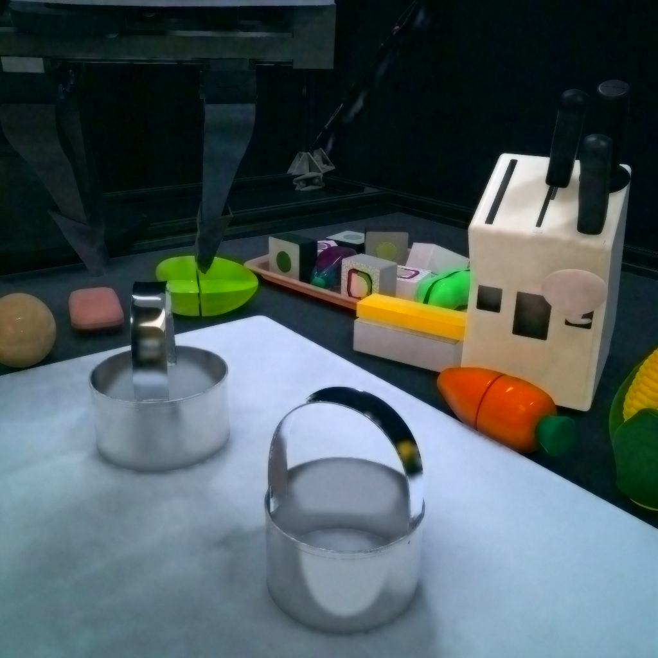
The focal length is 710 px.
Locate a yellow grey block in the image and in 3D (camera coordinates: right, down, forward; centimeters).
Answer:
(426, 353), at (6.1, 1.5, 44.1)

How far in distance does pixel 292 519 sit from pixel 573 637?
0.106 metres

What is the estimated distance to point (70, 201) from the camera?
280 millimetres

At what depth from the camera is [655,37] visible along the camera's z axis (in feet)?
2.009

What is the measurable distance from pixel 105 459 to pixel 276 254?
300mm

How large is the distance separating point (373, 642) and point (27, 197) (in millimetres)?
507

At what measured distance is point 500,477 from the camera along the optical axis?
1.044 ft

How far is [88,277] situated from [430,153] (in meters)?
0.439

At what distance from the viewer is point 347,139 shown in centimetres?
95.9

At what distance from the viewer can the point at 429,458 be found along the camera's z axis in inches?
13.08

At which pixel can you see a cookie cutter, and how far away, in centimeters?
[139, 408], 30.4 centimeters

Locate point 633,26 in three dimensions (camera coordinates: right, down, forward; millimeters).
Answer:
(270, -268, 625)

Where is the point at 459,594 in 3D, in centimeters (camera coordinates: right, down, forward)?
(4.6, 9.4, 25.0)

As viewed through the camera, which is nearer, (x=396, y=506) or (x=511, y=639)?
(x=511, y=639)

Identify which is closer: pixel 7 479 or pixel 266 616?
pixel 266 616

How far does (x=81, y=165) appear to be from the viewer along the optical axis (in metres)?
0.296

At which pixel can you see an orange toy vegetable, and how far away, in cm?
(526, 409), 33.6 cm

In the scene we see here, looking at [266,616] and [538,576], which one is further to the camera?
[538,576]

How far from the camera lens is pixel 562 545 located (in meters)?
0.276

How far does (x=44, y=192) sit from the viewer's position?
23.92 inches
